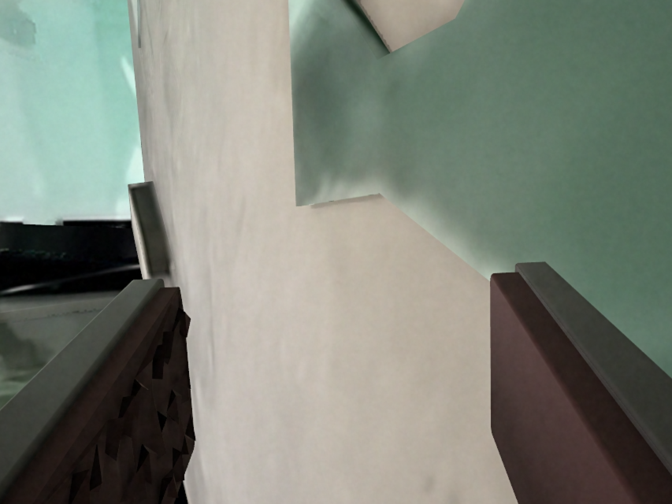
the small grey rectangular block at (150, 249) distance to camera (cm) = 93
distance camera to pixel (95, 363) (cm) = 7
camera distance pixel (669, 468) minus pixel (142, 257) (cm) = -89
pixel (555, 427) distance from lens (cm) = 7
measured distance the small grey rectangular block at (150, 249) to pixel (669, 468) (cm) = 91
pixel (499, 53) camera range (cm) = 17
